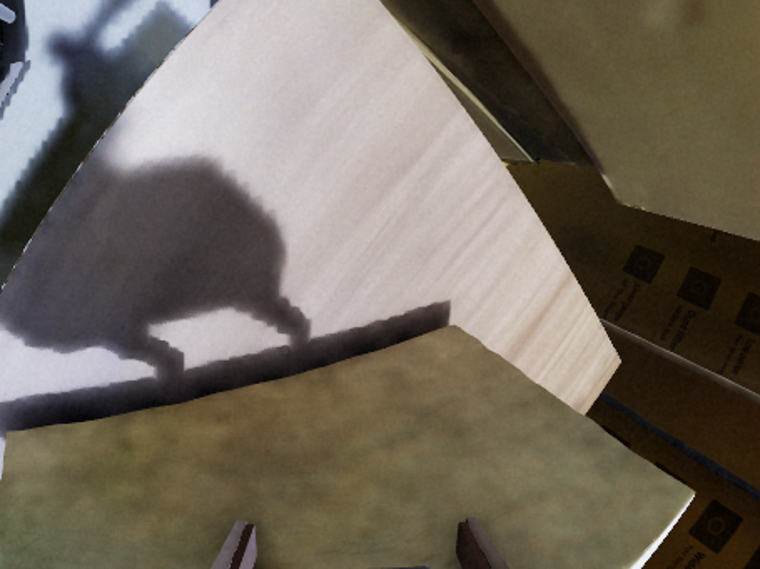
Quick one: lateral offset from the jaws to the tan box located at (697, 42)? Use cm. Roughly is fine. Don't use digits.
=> Twenty-six centimetres to the right
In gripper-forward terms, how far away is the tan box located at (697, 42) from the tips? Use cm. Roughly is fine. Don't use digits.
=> Nine centimetres
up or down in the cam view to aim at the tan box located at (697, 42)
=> Up
